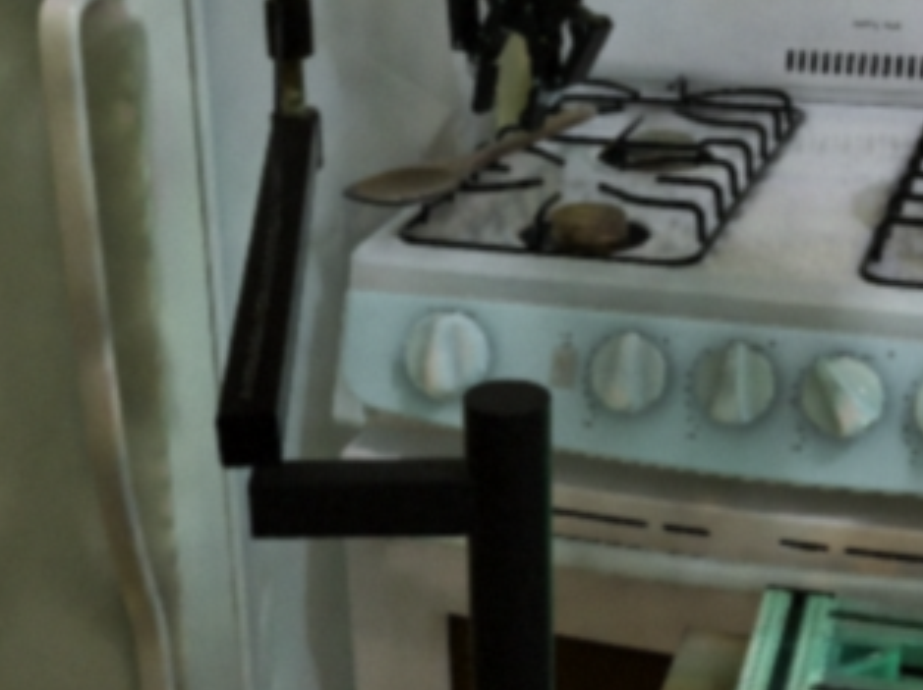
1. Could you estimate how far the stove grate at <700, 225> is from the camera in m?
1.24 m
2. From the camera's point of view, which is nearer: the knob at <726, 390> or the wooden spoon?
the knob
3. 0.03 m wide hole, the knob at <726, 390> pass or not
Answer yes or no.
no
